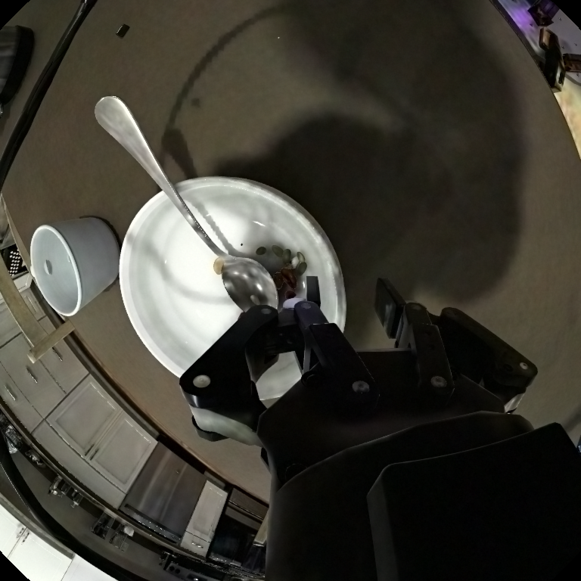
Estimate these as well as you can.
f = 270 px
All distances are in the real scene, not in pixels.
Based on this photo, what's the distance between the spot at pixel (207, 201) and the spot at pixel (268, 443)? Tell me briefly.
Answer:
About 0.167 m apart.
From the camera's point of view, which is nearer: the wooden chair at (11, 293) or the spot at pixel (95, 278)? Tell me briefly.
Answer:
the spot at pixel (95, 278)
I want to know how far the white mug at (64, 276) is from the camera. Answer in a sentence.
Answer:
Its depth is about 0.225 m.
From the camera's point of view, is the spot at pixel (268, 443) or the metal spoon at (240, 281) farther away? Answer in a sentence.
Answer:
It would be the metal spoon at (240, 281).
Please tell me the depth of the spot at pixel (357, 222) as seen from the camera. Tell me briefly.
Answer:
Maybe 0.198 m.
